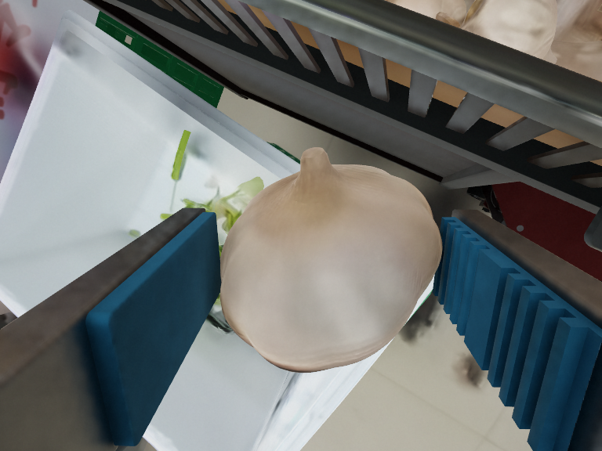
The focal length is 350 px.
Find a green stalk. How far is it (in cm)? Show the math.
Pixel: (178, 156)
Edge pixels: (173, 179), (186, 130)
Apparent span = √((186 - 173)² + (179 - 130)²) = 51 px
Real span ≈ 10.8 cm
Distance from the camera = focal length × real span / apparent span = 350 × 10.8 / 51 = 74.1 cm
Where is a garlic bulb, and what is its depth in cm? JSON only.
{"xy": [370, 231], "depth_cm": 7.1}
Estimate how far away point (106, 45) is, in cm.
45.9
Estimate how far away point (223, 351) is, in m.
0.687
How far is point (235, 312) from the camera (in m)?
0.078
